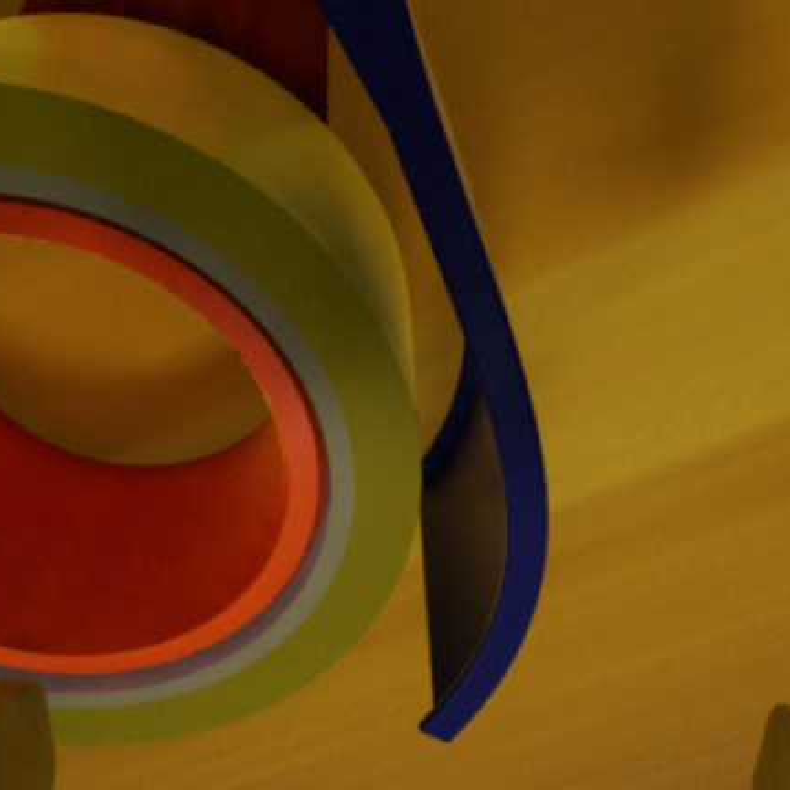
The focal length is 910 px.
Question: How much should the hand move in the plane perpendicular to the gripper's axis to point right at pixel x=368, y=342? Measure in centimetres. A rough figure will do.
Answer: Left 0 centimetres, up 3 centimetres

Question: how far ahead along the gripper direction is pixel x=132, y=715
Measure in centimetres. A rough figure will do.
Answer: 3 centimetres

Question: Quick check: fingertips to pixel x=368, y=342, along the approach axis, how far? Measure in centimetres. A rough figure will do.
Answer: 3 centimetres

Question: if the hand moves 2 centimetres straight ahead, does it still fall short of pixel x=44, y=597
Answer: Yes

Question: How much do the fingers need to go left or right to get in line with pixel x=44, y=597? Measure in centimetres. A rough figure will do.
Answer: Left 6 centimetres

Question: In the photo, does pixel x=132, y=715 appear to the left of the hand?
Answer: Yes

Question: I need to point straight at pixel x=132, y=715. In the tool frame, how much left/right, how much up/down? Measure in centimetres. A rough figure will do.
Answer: Left 4 centimetres, down 3 centimetres

